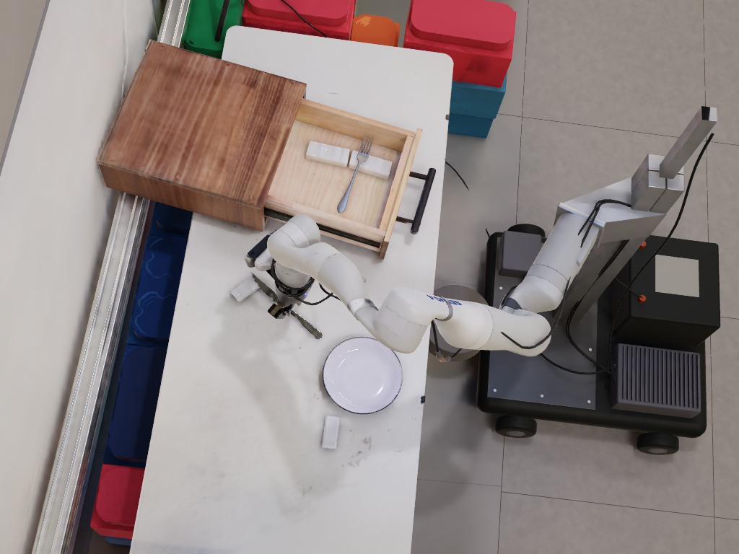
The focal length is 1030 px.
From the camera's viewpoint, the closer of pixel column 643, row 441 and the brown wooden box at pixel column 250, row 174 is the brown wooden box at pixel column 250, row 174.
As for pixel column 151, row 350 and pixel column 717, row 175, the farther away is pixel column 717, row 175.
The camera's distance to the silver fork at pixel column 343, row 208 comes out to 250 cm.
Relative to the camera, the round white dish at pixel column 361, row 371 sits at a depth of 237 cm.
